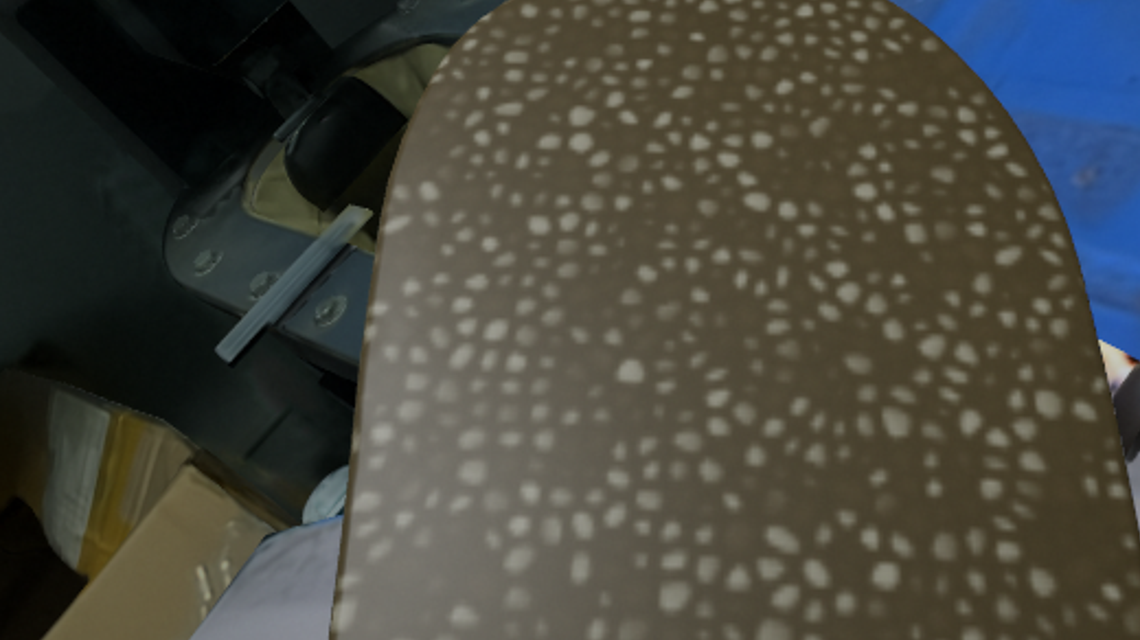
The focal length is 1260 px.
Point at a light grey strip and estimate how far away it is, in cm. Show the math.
Location: (340, 237)
Opposite edges: (223, 359), (360, 208)
Size in the image = √((360 − 223)² + (359 − 208)²) = 204 px
Real size ≈ 9.4 cm
Depth = focal length × real size / size in the image = 1260 × 9.4 / 204 = 58.1 cm
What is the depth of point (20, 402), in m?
0.872
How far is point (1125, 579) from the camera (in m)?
0.096
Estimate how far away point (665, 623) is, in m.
0.094
